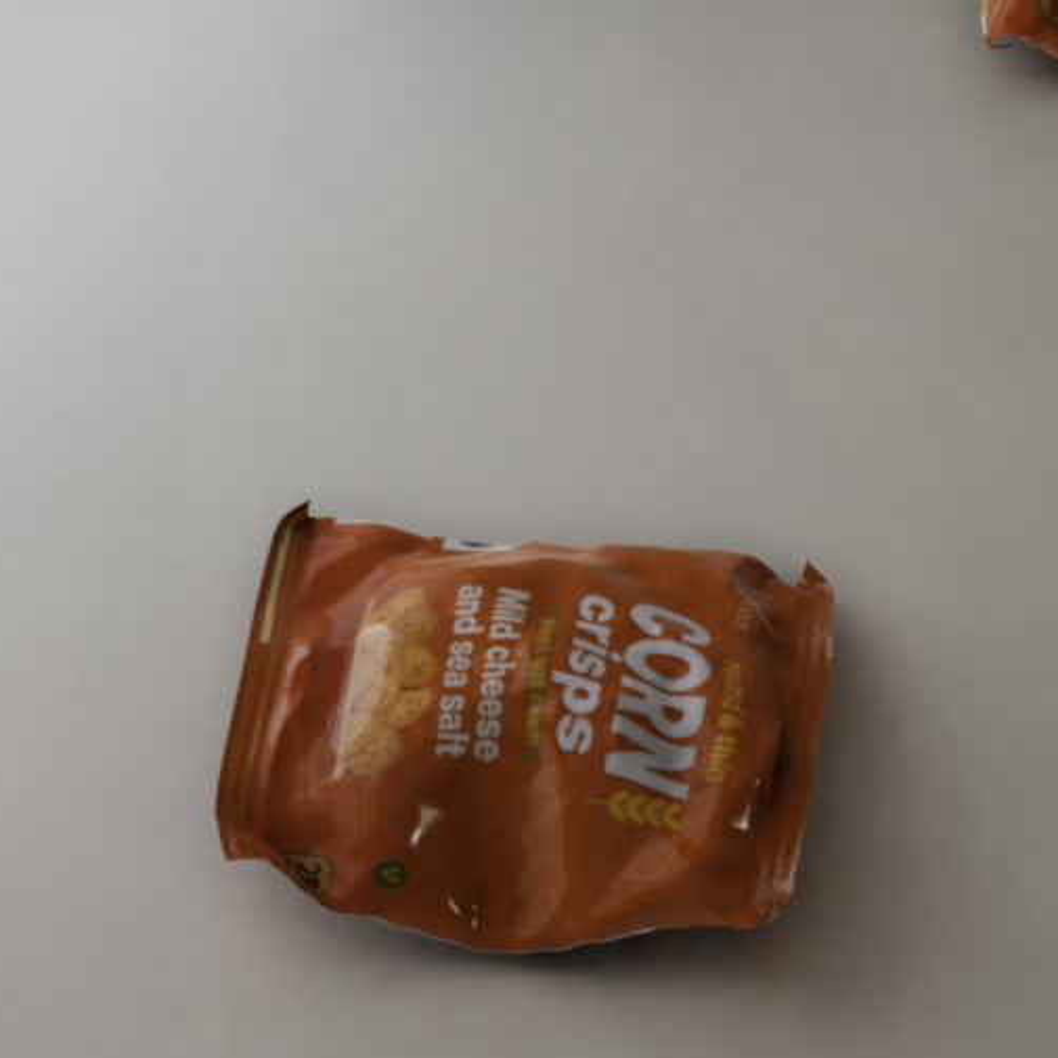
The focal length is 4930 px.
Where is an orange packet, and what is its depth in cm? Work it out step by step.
Pixel: (495, 715)
Opposite edges: (234, 707), (812, 775)
Apparent span = sqrt((812 - 234)^2 + (775 - 707)^2) = 582 px
Real span: about 14.7 cm
Depth = focal length * real span / apparent span = 4930 * 14.7 / 582 = 124.5 cm
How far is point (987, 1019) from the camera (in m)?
1.199
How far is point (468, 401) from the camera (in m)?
1.355
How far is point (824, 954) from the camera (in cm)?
121.6
